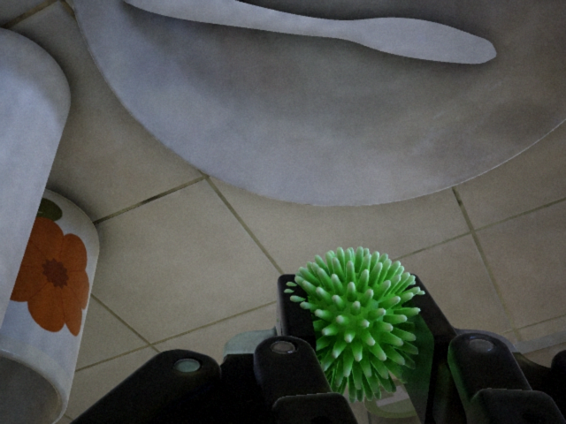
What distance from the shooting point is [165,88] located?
26.7 cm

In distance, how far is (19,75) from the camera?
253mm

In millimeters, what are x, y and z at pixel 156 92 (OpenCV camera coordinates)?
(-52, -49, 265)

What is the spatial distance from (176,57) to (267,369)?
179 millimetres

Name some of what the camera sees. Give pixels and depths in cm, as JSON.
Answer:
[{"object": "white knife", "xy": [392, 32], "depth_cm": 25.9}]

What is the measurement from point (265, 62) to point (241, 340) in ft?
0.547

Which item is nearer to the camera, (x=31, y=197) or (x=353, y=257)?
(x=353, y=257)

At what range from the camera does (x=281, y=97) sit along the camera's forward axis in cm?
28.7

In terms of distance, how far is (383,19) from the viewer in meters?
0.256

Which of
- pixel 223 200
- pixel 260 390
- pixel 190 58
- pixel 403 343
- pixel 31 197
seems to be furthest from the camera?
pixel 223 200

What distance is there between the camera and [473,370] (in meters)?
0.116

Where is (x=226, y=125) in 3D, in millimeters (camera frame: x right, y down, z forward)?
(-25, -38, 285)

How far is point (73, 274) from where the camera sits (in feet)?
1.026

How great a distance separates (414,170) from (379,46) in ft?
0.216

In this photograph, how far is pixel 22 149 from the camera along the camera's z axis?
0.771ft

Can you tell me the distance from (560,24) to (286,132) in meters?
0.122

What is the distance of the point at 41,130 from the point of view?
0.251 metres

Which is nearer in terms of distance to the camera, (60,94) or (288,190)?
(60,94)
